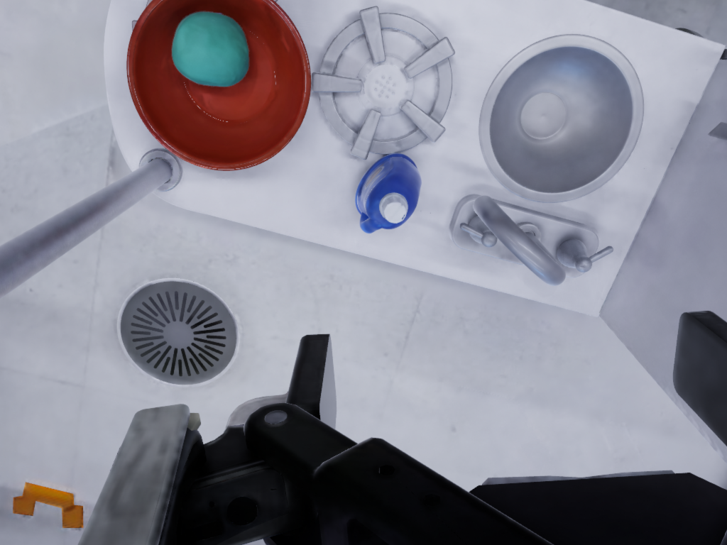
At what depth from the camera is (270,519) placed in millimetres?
112

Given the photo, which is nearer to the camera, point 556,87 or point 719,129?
point 719,129

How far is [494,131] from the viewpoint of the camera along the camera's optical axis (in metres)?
0.676

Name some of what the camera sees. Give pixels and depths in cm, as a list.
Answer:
- green ball [216,43]: 53.0 cm
- toy sink [534,147]: 70.5 cm
- blue detergent bottle [383,173]: 58.4 cm
- faucet spout [545,260]: 51.7 cm

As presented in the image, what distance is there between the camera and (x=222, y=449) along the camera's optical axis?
4.44 inches

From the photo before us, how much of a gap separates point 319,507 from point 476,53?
58.7 cm

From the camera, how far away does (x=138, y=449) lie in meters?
0.098

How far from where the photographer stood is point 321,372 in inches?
5.23

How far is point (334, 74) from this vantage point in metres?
0.617

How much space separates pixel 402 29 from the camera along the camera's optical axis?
595 millimetres

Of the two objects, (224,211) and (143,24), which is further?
(224,211)

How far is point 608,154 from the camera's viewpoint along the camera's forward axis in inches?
26.25

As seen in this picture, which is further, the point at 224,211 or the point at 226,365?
the point at 226,365

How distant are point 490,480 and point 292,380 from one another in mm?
50

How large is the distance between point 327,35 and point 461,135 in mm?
164

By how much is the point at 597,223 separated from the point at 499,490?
0.634m

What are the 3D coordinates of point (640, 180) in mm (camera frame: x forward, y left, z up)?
(661, -291, 96)

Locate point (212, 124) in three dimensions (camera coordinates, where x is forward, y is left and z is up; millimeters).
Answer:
(602, 145, 142)
